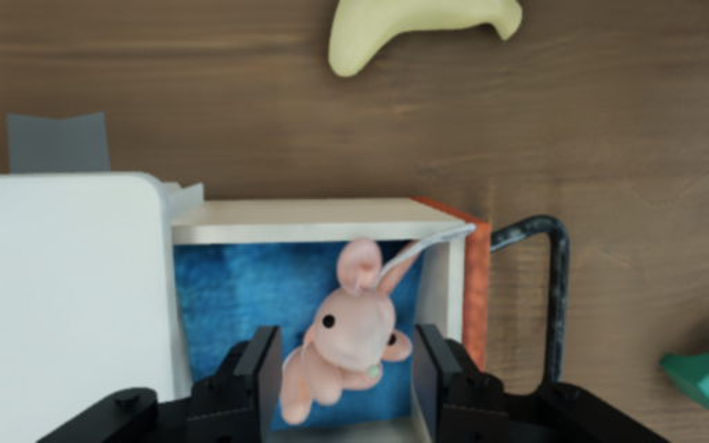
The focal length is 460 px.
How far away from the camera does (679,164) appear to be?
10.53 inches

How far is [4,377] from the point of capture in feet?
0.455

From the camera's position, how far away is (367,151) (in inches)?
9.61

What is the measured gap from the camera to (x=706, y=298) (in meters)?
0.283

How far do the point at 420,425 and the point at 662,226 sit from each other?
185 millimetres

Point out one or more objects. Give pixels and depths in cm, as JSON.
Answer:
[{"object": "drawer", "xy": [456, 302], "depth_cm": 17.1}, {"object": "pink bunny toy", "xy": [369, 323], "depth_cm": 16.6}]

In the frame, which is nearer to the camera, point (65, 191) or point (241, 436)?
point (241, 436)

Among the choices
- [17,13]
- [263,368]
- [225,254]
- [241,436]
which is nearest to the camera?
[241,436]

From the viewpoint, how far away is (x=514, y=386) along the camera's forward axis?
0.275 meters

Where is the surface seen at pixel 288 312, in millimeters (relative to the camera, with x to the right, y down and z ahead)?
(-28, 39, 198)

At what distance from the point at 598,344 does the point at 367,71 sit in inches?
8.24

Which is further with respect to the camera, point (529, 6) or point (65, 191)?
point (529, 6)

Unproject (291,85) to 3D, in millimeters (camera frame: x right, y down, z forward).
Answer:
(-32, -69, 234)

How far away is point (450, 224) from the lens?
166 mm

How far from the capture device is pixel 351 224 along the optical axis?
162 mm

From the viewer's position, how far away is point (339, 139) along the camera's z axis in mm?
241

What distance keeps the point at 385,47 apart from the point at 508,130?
8.0 cm
